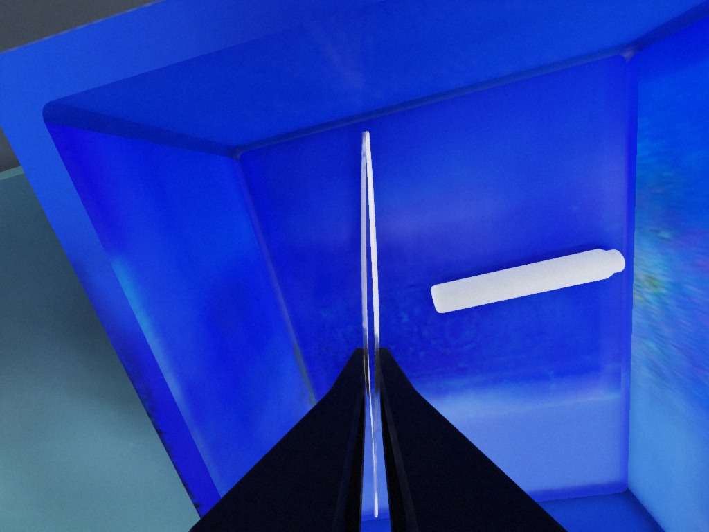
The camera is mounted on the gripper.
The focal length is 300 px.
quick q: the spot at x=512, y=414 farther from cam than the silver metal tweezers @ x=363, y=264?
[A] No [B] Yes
[B] Yes
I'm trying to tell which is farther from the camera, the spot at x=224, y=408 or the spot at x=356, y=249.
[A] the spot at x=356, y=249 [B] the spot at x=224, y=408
[A] the spot at x=356, y=249
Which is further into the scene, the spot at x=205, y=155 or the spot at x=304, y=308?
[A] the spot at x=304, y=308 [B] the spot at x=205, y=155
[A] the spot at x=304, y=308
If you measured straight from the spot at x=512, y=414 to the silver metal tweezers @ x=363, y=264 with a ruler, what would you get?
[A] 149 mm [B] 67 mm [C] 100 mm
[C] 100 mm
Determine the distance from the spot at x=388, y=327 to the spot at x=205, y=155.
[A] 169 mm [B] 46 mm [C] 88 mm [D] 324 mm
[C] 88 mm
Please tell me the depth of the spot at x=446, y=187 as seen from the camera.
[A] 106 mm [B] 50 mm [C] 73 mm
[A] 106 mm
